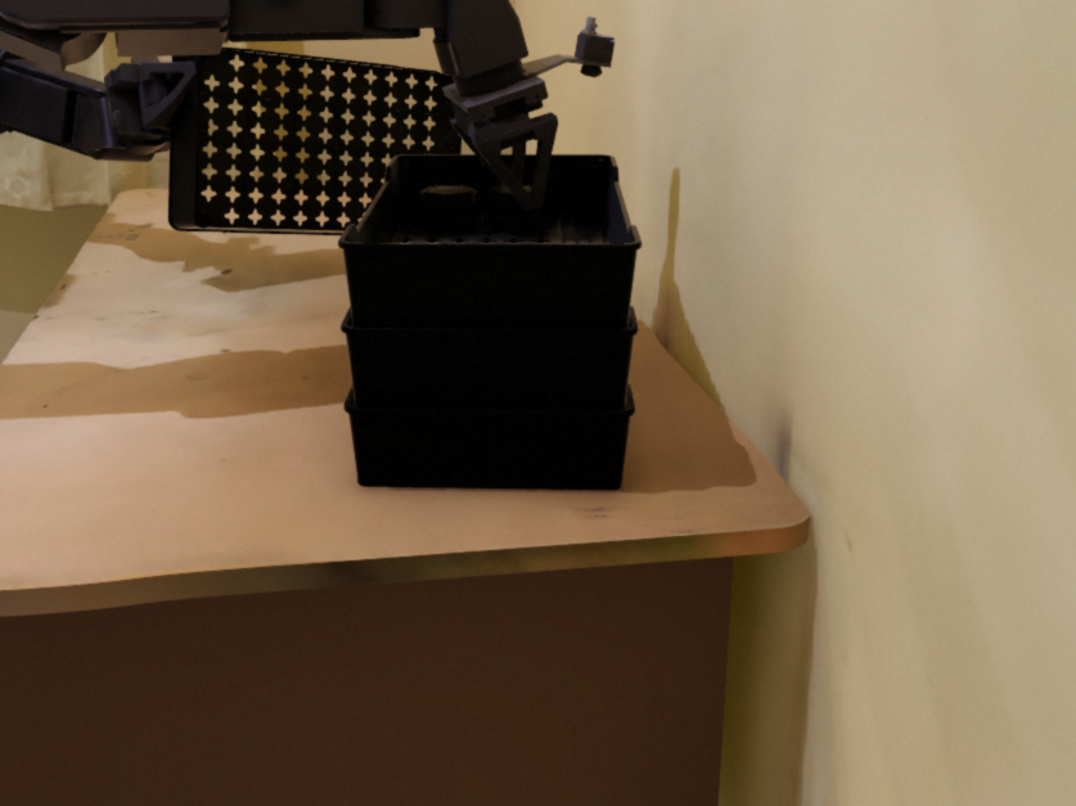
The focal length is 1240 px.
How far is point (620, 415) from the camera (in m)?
0.80
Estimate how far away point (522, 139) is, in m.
0.98
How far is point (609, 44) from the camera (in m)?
1.00
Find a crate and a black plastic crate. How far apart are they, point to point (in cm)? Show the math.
Crate: pixel (577, 385), depth ≈ 80.3 cm
Black plastic crate: pixel (188, 145), depth ≈ 125.1 cm
Gap across the image ≈ 42.0 cm
Depth gap = 125.1 - 80.3 = 44.8 cm
Total distance = sqrt(gap across the image^2 + depth gap^2) = sqrt(42.0^2 + 44.8^2) = 61.4 cm
